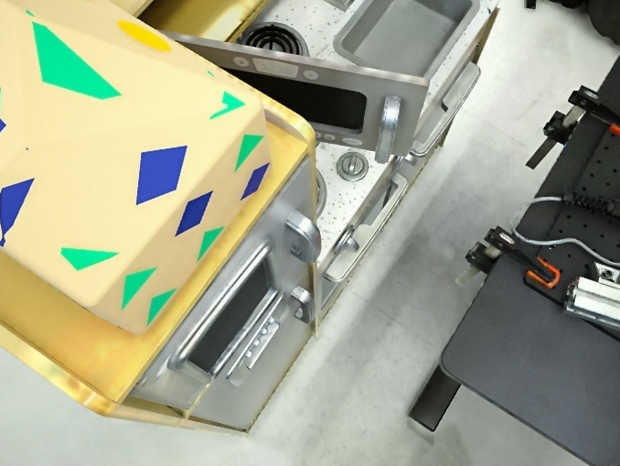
distance to point (x=301, y=409) minus distance to the patterned block at (x=43, y=173) ... 108.9 cm
the appliance door at (x=209, y=345) camera range ... 62.8 cm
point (x=481, y=117) depth estimate ... 168.9 cm
